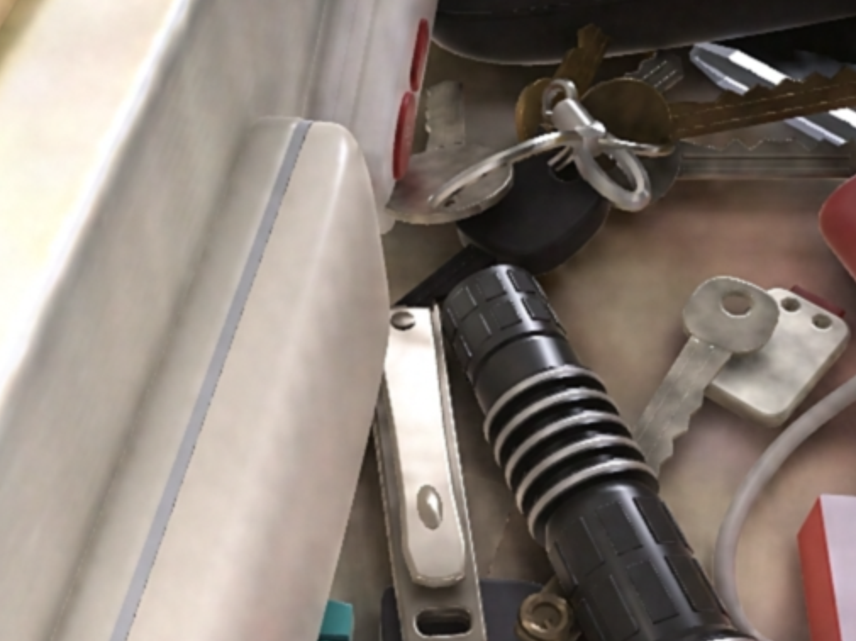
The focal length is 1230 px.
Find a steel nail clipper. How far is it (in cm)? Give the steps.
Position in the image: (417, 453)
Edge pixels: (381, 490), (464, 478)
Span in pixels = √((464 - 381)² + (490 - 478)²) = 84 px
True span ≈ 1.3 cm
Distance = focal length × true span / span in pixels = 1230 × 1.3 / 84 = 19.0 cm
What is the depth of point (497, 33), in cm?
24.1
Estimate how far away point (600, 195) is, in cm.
21.6
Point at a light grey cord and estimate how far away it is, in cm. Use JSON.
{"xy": [751, 480], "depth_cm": 19.7}
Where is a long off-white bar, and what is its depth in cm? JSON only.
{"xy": [272, 395], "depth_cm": 15.0}
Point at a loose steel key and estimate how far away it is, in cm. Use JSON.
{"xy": [700, 358], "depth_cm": 20.8}
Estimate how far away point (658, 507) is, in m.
0.18
